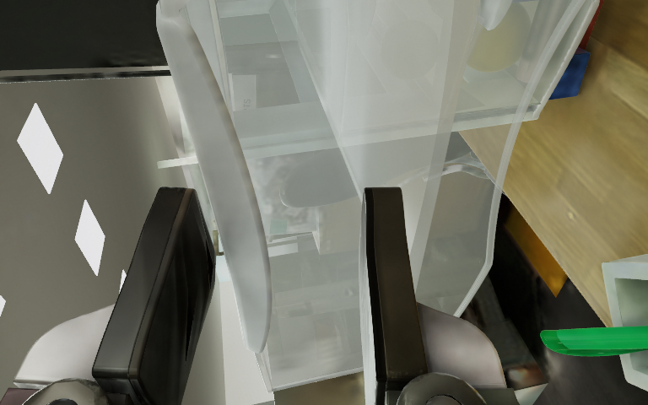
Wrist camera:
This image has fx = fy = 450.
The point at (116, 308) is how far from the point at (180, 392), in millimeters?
~20 millimeters
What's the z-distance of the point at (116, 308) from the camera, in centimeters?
~7 centimeters
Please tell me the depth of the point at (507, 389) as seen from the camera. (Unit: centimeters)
~6 centimeters
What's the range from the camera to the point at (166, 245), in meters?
~0.07 meters
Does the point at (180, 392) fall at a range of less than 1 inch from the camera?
no
